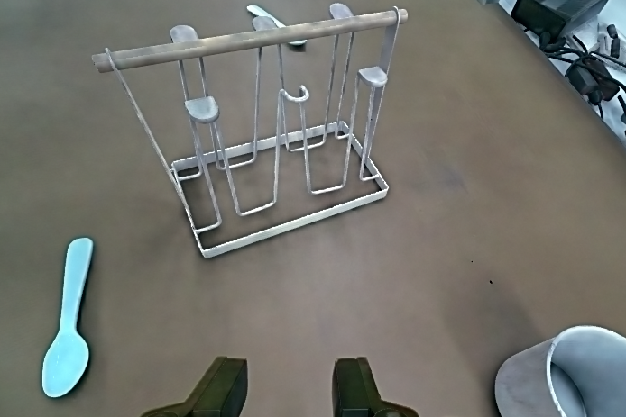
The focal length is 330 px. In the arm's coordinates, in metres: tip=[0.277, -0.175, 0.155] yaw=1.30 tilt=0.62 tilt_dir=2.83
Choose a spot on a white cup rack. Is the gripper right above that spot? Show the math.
White cup rack: at (183, 37)
Spot straight below the gripper: (296, 400)
Error right in the picture ≈ -0.101 m
Error up in the picture ≈ 0.260 m
Picture right, in the arm's axes = (cos(yaw), sin(yaw)) = (cos(1.30), sin(1.30)) = (0.267, 0.964)
Picture up, in the arm's axes = (-sin(yaw), cos(yaw)) = (-0.964, 0.267)
Move = error right * picture right + error up * picture up = -0.101 * (0.267, 0.964) + 0.260 * (-0.964, 0.267) = (-0.278, -0.028) m
Goal = tip + move = (0.277, -0.175) + (-0.278, -0.028) = (-0.001, -0.203) m
Distance to move = sqrt((-0.278)^2 + (-0.028)^2) = 0.279 m
Lined up (within 0.02 m)? 0.279 >= 0.02, so no
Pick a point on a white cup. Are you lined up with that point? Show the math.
White cup: at (572, 391)
Spot straight below the gripper: (296, 400)
Error right in the picture ≈ 0.258 m
Error up in the picture ≈ 0.004 m
Picture right, in the arm's axes = (cos(yaw), sin(yaw)) = (cos(1.30), sin(1.30)) = (0.267, 0.964)
Picture up, in the arm's axes = (-sin(yaw), cos(yaw)) = (-0.964, 0.267)
Move = error right * picture right + error up * picture up = 0.258 * (0.267, 0.964) + 0.004 * (-0.964, 0.267) = (0.065, 0.250) m
Goal = tip + move = (0.277, -0.175) + (0.065, 0.250) = (0.342, 0.075) m
Distance to move = sqrt(0.065^2 + 0.250^2) = 0.258 m
Lined up (within 0.02 m)? 0.258 >= 0.02, so no
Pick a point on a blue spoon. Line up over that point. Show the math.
Blue spoon: at (64, 354)
Spot straight below the gripper: (296, 400)
Error right in the picture ≈ -0.203 m
Error up in the picture ≈ 0.038 m
Picture right, in the arm's axes = (cos(yaw), sin(yaw)) = (cos(1.30), sin(1.30)) = (0.267, 0.964)
Picture up, in the arm's axes = (-sin(yaw), cos(yaw)) = (-0.964, 0.267)
Move = error right * picture right + error up * picture up = -0.203 * (0.267, 0.964) + 0.038 * (-0.964, 0.267) = (-0.091, -0.186) m
Goal = tip + move = (0.277, -0.175) + (-0.091, -0.186) = (0.186, -0.361) m
Distance to move = sqrt((-0.091)^2 + (-0.186)^2) = 0.207 m
Lined up before moving (within 0.02 m)? 0.207 >= 0.02, so no
